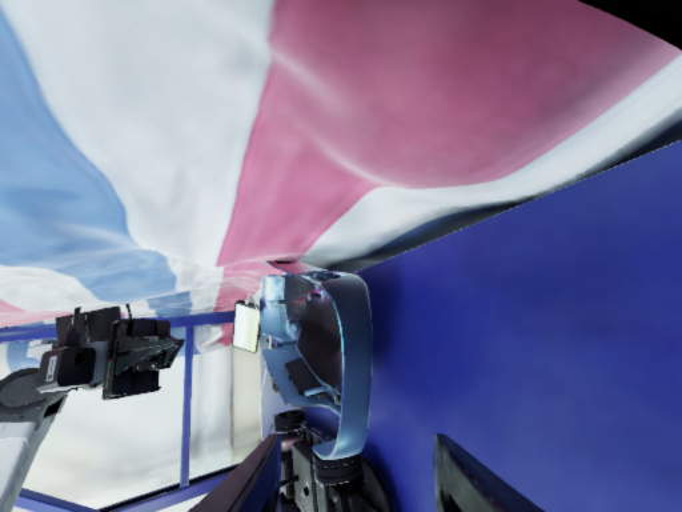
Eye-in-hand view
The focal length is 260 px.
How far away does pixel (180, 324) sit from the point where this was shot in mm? 647 millimeters.
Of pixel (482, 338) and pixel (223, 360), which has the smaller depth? Pixel (482, 338).
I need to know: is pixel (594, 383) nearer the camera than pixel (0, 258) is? Yes.
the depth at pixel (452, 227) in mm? 217 millimeters.
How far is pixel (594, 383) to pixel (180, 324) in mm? 752 millimeters.
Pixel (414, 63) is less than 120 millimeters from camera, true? Yes.
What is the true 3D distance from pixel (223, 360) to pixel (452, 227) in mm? 770 millimeters.
